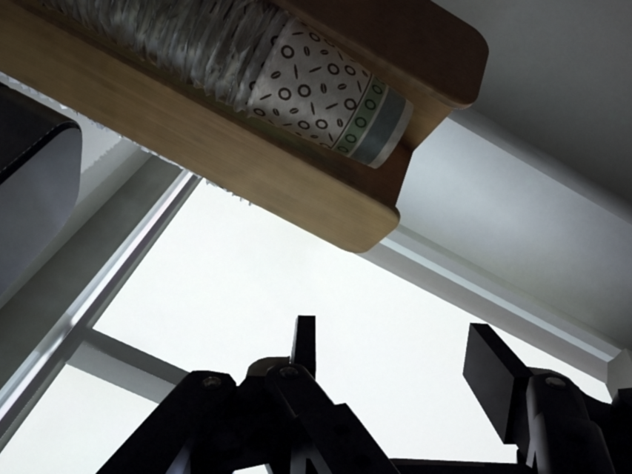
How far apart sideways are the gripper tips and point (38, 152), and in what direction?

Left 19.5 cm.

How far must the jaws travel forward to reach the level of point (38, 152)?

Approx. 13.8 cm.

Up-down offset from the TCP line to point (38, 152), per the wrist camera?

Up 5.9 cm.

